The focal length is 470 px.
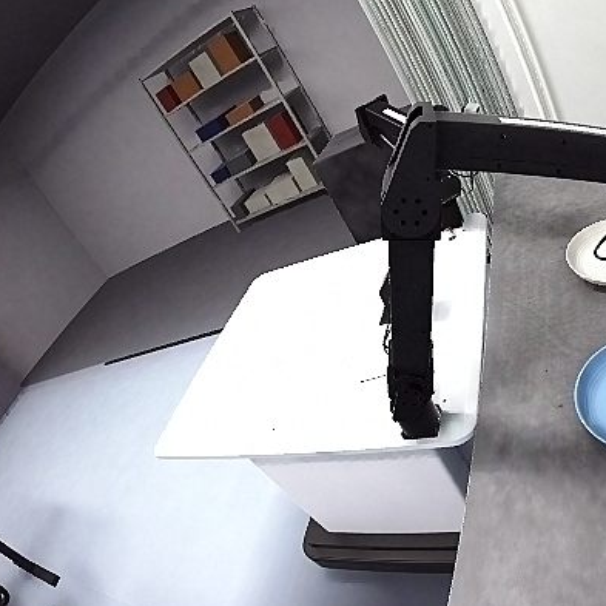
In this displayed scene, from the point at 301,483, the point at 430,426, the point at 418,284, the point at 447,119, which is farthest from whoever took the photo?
the point at 301,483

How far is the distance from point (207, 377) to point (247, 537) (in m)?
0.890

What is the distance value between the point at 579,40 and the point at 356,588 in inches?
78.99

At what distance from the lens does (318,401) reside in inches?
33.41

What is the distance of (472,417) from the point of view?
0.641 metres

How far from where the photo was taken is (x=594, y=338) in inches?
24.34

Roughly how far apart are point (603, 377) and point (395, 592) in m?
0.994

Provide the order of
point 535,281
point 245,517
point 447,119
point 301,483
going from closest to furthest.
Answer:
point 447,119 < point 535,281 < point 301,483 < point 245,517

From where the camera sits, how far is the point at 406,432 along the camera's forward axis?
657mm

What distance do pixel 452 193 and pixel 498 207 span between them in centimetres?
14.2

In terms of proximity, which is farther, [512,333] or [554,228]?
[554,228]

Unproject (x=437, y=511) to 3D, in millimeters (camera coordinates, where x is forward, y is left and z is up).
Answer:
(1034, -319, -505)

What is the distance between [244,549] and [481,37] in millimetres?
2191

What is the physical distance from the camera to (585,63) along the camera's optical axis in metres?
1.350

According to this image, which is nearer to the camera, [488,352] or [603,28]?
[488,352]

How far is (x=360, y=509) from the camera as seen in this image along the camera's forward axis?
3.735 feet

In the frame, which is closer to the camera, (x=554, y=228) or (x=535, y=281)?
(x=535, y=281)

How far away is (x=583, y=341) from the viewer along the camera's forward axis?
2.056 feet

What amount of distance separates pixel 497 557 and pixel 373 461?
0.509m

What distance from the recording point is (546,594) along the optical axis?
0.389m

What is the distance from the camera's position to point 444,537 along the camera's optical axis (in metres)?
1.101

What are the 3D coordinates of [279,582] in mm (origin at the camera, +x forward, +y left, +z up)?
(1422, 99, -950)

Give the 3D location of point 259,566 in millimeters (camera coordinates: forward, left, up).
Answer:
(1518, 175, -944)
